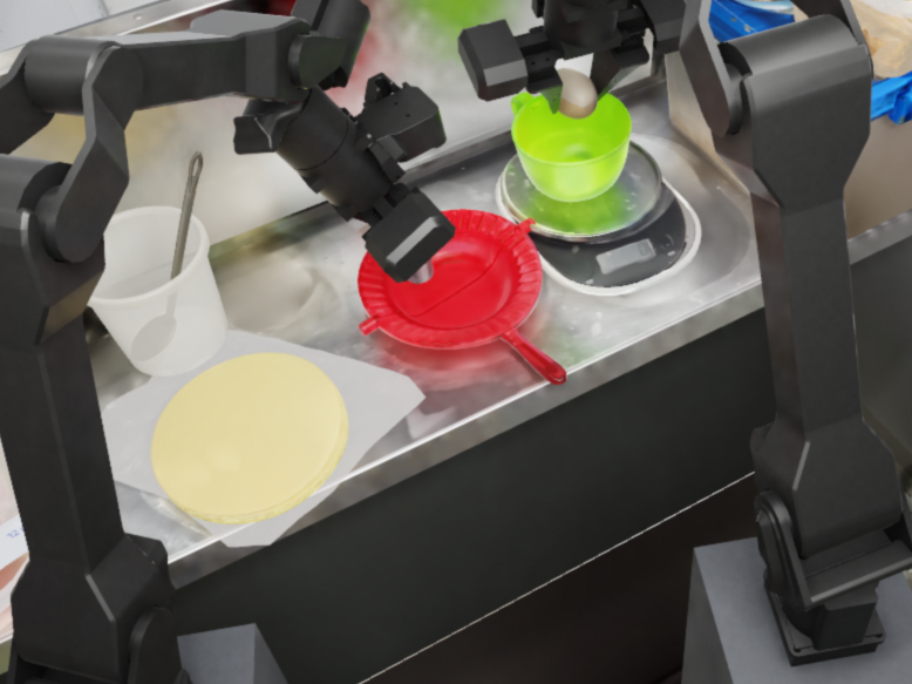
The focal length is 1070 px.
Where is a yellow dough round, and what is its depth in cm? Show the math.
Position in the image: (249, 438)
Endpoints: (157, 479), (336, 390)
Apparent span = sqrt((336 - 157)^2 + (479 - 390)^2) = 200 px
Physical span: about 15.4 cm
Distance = focal length * physical span / apparent span = 1070 * 15.4 / 200 = 82.4 cm
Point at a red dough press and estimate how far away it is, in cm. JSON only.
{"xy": [476, 264], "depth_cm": 98.1}
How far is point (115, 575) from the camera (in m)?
0.598
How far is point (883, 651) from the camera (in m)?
0.718
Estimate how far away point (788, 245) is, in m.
0.567
